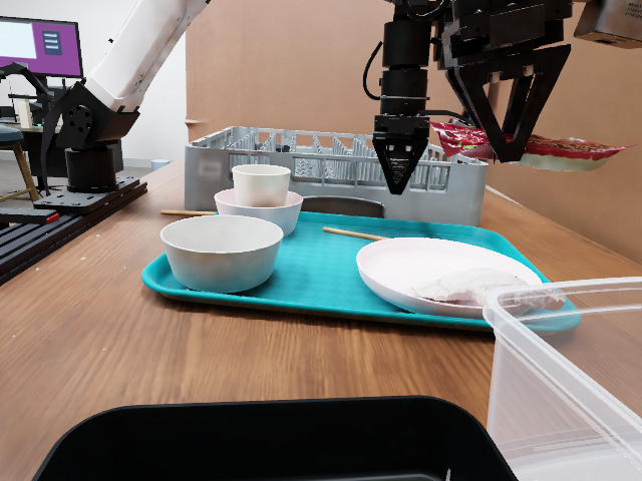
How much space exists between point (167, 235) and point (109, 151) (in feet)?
0.894

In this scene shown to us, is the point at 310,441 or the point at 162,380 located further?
the point at 162,380

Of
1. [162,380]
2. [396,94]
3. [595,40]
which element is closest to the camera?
[162,380]

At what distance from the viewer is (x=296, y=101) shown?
1.137 metres

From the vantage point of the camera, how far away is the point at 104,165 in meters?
0.603

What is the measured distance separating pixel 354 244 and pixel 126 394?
349mm

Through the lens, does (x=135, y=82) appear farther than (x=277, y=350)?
Yes

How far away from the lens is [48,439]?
22.9 centimetres

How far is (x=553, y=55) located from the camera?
10.44 inches

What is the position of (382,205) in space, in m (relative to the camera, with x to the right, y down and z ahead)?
(0.099, -0.056, 0.673)

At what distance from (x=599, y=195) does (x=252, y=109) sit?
0.839 meters

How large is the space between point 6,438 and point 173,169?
2.796 feet

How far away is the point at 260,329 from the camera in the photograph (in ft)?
1.148

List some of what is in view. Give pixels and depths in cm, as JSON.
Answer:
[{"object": "red snack wrapper", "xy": [573, 156], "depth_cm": 29.8}, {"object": "wooden chopstick", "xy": [366, 236], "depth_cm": 57.5}, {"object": "white crumpled tissue", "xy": [475, 283], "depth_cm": 39.8}]

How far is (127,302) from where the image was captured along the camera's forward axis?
37.9 cm

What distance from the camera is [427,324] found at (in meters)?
0.363

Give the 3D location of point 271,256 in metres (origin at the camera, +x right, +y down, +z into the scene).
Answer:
(-0.048, 0.015, 0.402)

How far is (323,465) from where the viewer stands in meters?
0.209
